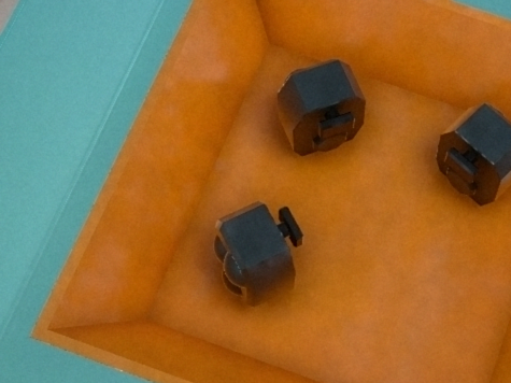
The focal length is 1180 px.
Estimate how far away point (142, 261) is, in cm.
31.7
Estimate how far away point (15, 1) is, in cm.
36.0
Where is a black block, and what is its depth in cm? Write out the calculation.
Position in the image: (329, 91)
Edges: (282, 123), (361, 89)
Span in pixels = √((361 − 282)² + (123 − 89)²) = 86 px
Actual span ≈ 2.5 cm
Distance = focal length × actual span ÷ span in pixels = 1180 × 2.5 ÷ 86 = 34.3 cm
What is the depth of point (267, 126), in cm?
34.2
